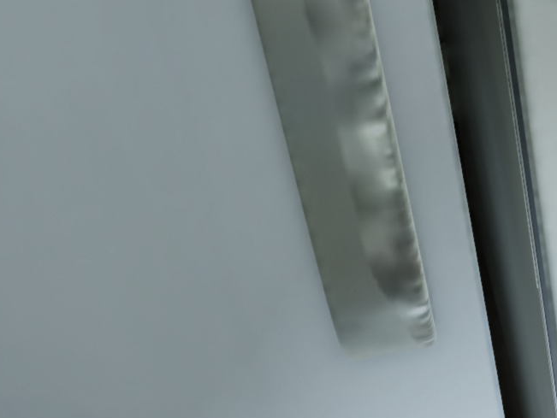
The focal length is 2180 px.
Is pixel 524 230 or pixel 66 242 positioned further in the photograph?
pixel 524 230

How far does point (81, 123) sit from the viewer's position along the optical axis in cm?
91.2

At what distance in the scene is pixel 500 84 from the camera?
3.808 feet

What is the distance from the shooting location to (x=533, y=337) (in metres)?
1.336

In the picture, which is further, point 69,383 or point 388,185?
point 69,383

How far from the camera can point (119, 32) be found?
2.898 ft

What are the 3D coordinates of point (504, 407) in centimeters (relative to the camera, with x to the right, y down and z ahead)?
(18.4, 16.2, 178.7)

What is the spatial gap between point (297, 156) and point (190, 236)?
0.331ft

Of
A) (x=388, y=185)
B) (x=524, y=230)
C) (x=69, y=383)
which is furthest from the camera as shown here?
(x=524, y=230)

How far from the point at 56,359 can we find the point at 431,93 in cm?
21.9

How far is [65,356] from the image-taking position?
1002mm

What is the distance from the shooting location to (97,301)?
98.1 centimetres

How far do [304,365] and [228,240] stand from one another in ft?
0.293

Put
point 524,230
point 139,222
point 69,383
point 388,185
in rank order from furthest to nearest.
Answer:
point 524,230 > point 69,383 > point 139,222 > point 388,185

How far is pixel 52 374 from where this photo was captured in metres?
1.009

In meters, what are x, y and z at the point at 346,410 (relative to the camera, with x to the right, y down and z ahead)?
(0.032, 0.097, 1.046)

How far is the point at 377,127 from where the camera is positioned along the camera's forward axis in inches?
34.26

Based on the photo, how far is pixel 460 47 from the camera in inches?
60.66

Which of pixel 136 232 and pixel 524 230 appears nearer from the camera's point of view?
pixel 136 232

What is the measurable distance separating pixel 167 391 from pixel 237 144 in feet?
0.495

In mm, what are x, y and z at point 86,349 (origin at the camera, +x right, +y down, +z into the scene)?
(-88, 64, 1000)

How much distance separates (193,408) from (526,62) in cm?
22.5

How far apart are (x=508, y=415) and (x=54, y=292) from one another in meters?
0.865
